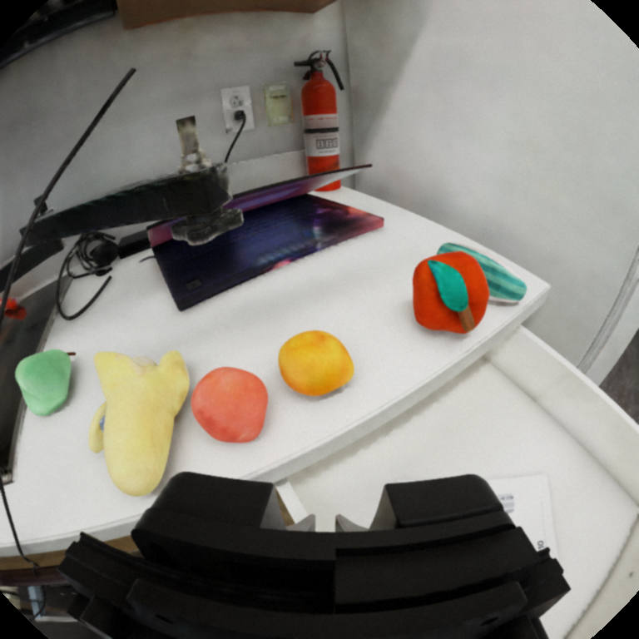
(1) Say the depth of the fire extinguisher at 314,109.
a. 29 centimeters
b. 53 centimeters
Solution: b
(2) how far is the pale yellow toy at 136,433 from the point at 570,478 in real life
a. 8 centimeters
b. 27 centimeters
c. 15 centimeters
d. 49 centimeters
Solution: d
(3) Please tell me the depth of the pale yellow toy at 136,433 as seen from the camera.
a. 15 centimeters
b. 32 centimeters
Solution: a
(4) depth of the small orange toy fruit at 333,367
a. 20 centimeters
b. 80 centimeters
c. 32 centimeters
d. 51 centimeters
Solution: a
(5) Range to the point at 568,359?
a. 37 centimeters
b. 13 centimeters
c. 64 centimeters
d. 22 centimeters
Solution: a
(6) I'd like to know which is nearer the camera: the point at 508,126 or the red toy at 234,417.
a. the point at 508,126
b. the red toy at 234,417
Solution: b
(7) From the camera's viewpoint, is the point at 445,359 closer in than the point at 364,126?
a. Yes
b. No
Solution: a
(8) What's the depth of the point at 570,478 in this frame?
a. 44 centimeters
b. 25 centimeters
c. 78 centimeters
Solution: b
